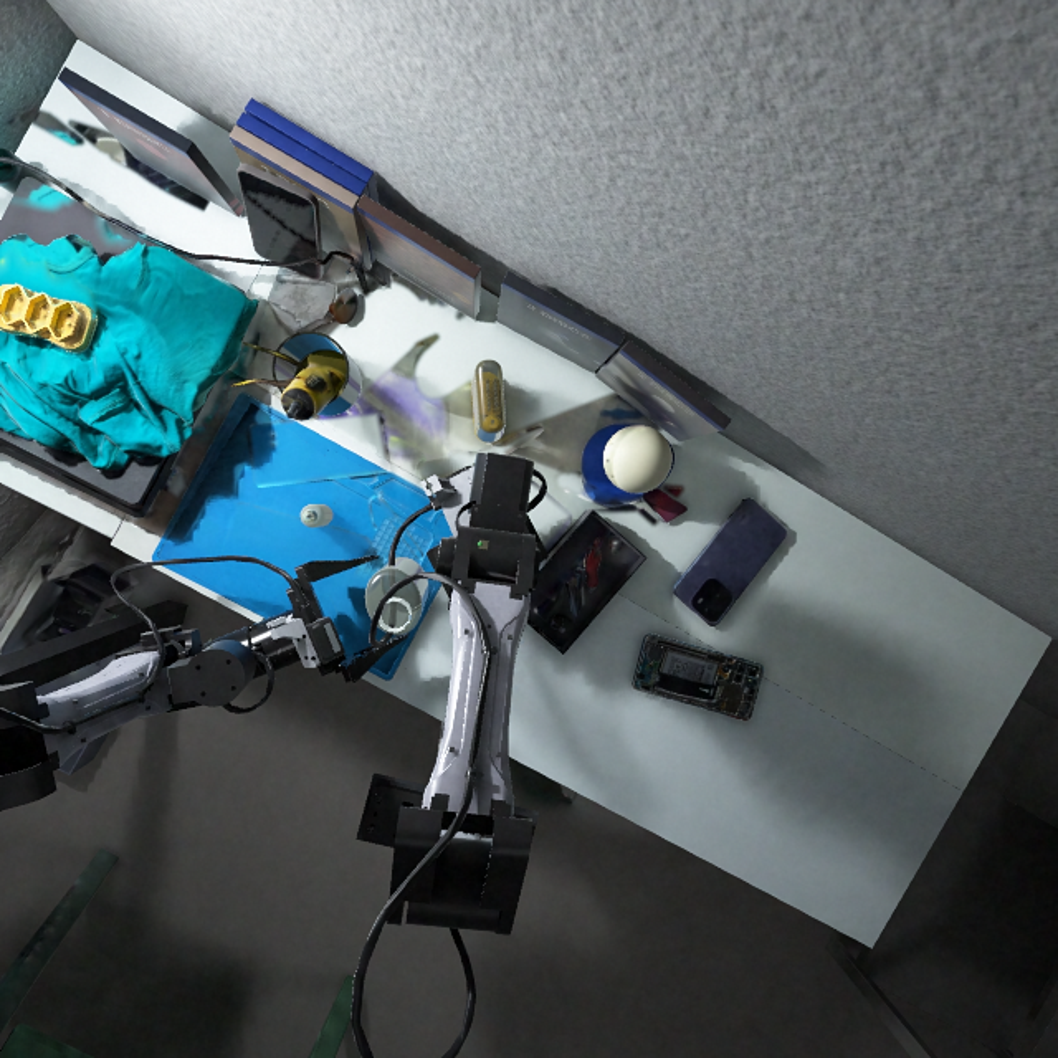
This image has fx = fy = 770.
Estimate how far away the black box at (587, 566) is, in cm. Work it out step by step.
True span ≈ 15.9 cm
Opposite edges: (534, 629), (618, 532)
Apparent span = √((618 - 534)² + (629 - 532)²) = 128 px
Distance = focal length · true span / apparent span = 770 · 15.9 / 128 = 95.6 cm
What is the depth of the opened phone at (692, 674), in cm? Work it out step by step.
True span ≈ 16.1 cm
Opposite edges: (638, 659), (758, 693)
Apparent span = √((758 - 638)² + (693 - 659)²) = 125 px
Distance = focal length · true span / apparent span = 770 · 16.1 / 125 = 99.2 cm
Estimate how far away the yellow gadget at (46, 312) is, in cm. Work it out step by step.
True span ≈ 4.2 cm
Opposite edges: (38, 338), (51, 297)
Apparent span = √((51 - 38)² + (338 - 297)²) = 43 px
Distance = focal length · true span / apparent span = 770 · 4.2 / 43 = 75.2 cm
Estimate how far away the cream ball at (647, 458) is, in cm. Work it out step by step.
True span ≈ 7.9 cm
Opposite edges: (603, 458), (672, 458)
Apparent span = 672 - 603 = 69 px
Distance = focal length · true span / apparent span = 770 · 7.9 / 69 = 88.2 cm
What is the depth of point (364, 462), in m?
0.93
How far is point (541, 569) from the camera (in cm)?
91.0
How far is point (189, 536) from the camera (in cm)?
91.4
